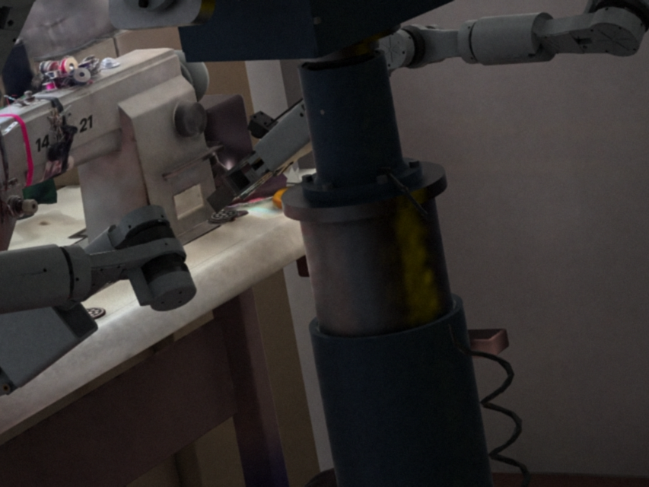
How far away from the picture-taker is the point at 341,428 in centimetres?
272.3

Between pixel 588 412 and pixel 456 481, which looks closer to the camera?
pixel 456 481

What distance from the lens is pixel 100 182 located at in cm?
344.4

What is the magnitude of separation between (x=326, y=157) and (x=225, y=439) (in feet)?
4.926

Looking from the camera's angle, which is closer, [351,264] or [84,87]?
[351,264]

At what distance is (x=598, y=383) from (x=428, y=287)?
6.188ft

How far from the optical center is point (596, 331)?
450.2 cm

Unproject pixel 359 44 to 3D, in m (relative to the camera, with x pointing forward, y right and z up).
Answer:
(2.616, 0.033, 0.187)

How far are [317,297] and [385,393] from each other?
0.116 metres

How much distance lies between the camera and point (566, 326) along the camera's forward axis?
4.529 m

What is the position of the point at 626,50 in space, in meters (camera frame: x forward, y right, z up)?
(3.151, 0.342, 0.218)

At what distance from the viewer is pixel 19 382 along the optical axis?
2727 millimetres

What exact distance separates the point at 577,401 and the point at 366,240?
1.961 meters

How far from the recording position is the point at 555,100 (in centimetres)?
441.2

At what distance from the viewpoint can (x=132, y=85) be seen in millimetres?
3421

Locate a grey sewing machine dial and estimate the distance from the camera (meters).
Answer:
(196, 119), 3.470 meters

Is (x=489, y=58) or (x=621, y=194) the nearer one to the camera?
(x=489, y=58)

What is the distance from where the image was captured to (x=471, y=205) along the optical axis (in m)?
4.553
